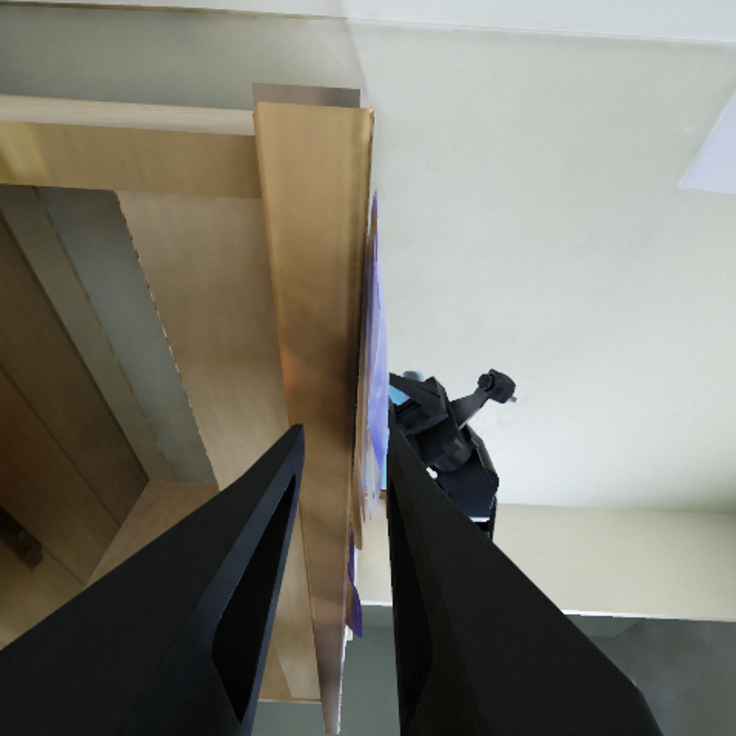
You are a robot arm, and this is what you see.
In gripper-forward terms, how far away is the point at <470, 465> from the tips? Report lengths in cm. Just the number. 18.0
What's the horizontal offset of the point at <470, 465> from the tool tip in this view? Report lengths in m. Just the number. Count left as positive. -0.122
